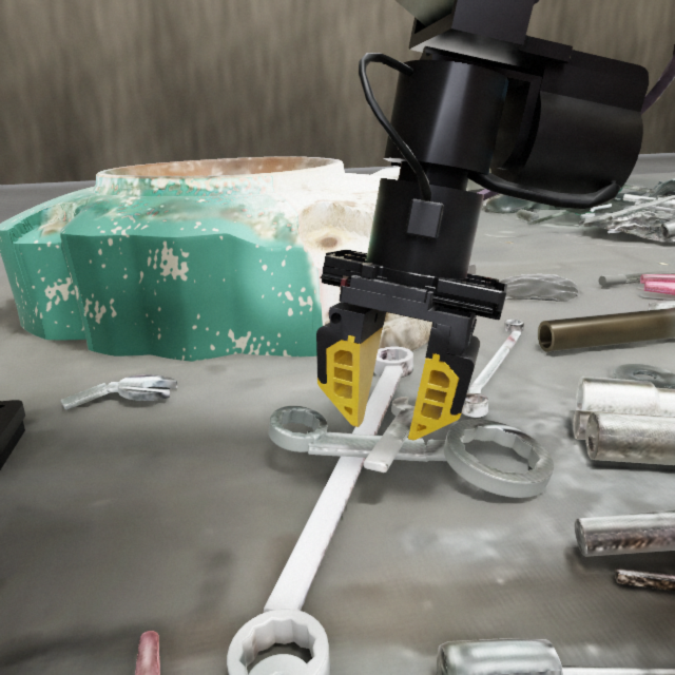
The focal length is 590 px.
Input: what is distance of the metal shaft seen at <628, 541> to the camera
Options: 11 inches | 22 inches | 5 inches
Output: 11 inches
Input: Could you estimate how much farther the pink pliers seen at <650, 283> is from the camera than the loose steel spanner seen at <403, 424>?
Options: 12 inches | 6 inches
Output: 12 inches
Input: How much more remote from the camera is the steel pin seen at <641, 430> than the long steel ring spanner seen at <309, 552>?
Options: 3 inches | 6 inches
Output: 3 inches
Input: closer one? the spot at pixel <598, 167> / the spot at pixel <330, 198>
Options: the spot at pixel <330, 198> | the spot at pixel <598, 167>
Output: the spot at pixel <598, 167>
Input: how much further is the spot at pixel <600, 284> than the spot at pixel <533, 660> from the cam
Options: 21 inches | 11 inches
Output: 21 inches
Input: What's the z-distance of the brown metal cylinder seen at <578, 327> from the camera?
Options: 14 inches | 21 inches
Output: 21 inches
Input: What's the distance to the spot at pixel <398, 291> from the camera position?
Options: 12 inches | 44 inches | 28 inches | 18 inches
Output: 12 inches
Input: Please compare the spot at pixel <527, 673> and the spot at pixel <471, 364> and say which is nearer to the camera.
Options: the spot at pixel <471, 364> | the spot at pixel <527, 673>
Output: the spot at pixel <527, 673>
